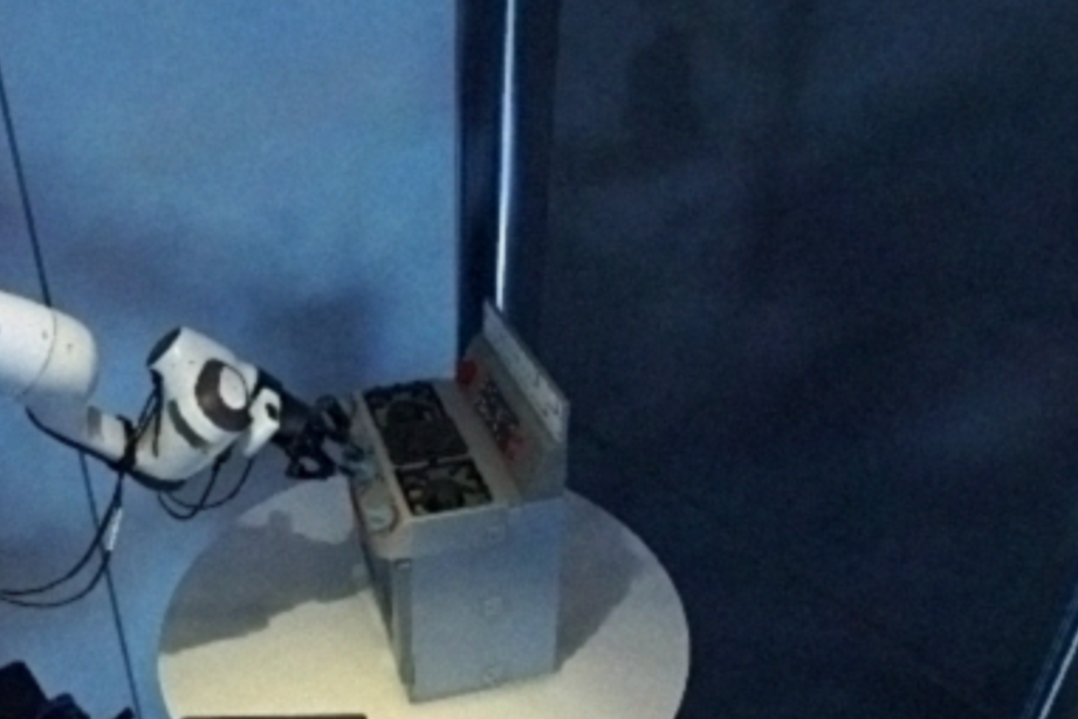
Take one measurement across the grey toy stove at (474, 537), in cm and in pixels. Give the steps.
Physical span ≈ 51.0 cm
Edges: (445, 379), (502, 687)
Span in the image = √((502 − 445)² + (687 − 379)²) = 313 px
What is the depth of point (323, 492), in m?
2.043
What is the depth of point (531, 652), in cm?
157.3
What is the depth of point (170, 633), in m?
1.700
